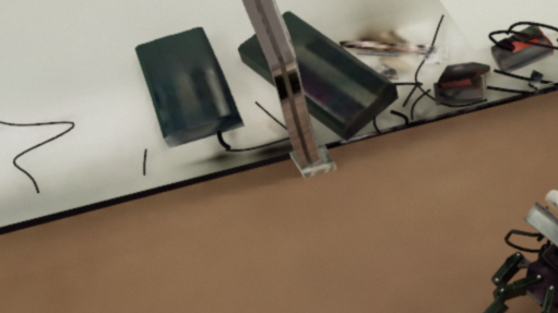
> Which one is more distant from the lens: pixel (x=211, y=181) or pixel (x=537, y=228)?
a. pixel (x=211, y=181)
b. pixel (x=537, y=228)
a. pixel (x=211, y=181)
> How far is pixel (x=22, y=92) from where the picture was taken?
a. 1.24 m
b. 1.93 m
b. 1.93 m
> Does pixel (x=70, y=16) fall at a range of less than 1.4 m from the camera?
a. No
b. Yes
a. No
> Checking: how far is pixel (x=462, y=7) from my camera right now?
a. 1.07 m
b. 3.15 m
c. 1.83 m
d. 0.62 m
c. 1.83 m
> Camera-to-pixel (x=141, y=155) range?
a. 5.35 m
b. 9.20 m
c. 1.81 m
d. 3.11 m
c. 1.81 m
> What's the distance to pixel (x=73, y=167) from the camera position?
a. 1.82 m
b. 2.67 m
a. 1.82 m
> How far would I have to move to get from pixel (x=22, y=92) to pixel (x=141, y=155) in a straight line?
a. 0.16 m
b. 0.31 m
b. 0.31 m
> Not the pixel distance, the real one: how far is pixel (x=211, y=181) from pixel (x=70, y=16)?
a. 1.47 m
b. 0.52 m
c. 0.31 m
d. 0.88 m
b. 0.52 m
